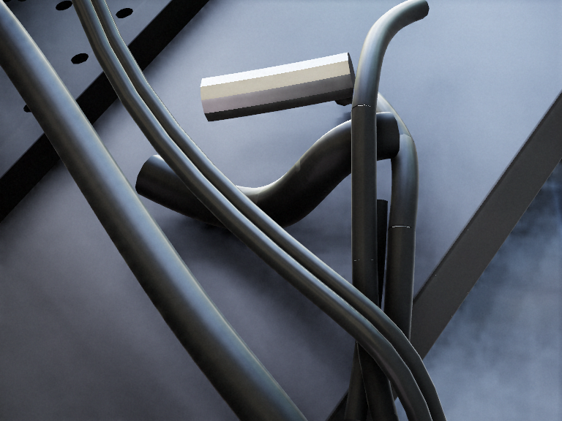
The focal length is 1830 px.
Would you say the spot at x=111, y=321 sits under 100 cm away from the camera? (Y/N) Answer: Y
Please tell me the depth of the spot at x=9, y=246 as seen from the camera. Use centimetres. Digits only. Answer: 52.8
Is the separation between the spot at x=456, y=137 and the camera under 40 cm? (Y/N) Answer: N
